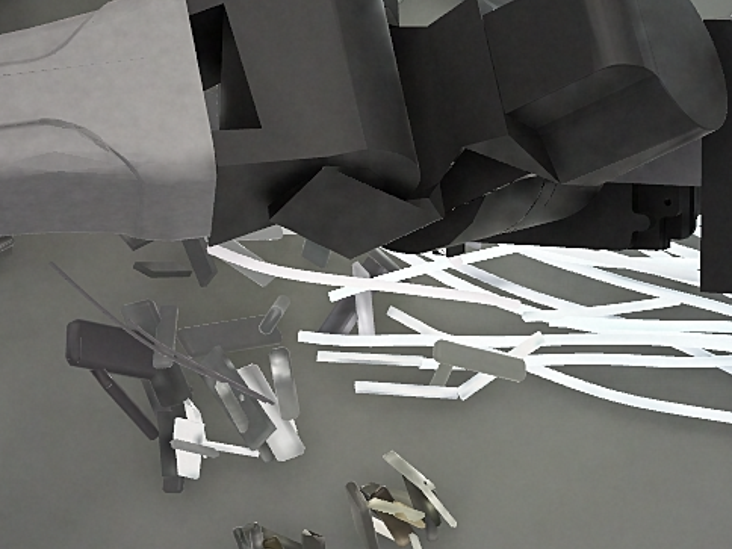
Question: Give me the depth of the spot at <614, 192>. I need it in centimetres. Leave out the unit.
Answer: 116.2

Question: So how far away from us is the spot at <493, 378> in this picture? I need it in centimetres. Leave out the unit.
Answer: 133.5

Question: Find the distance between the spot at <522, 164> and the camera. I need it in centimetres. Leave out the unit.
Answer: 105.4

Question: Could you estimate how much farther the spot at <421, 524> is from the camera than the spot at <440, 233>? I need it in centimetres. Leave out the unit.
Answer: 23.5

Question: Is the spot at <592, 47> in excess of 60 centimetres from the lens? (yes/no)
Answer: yes

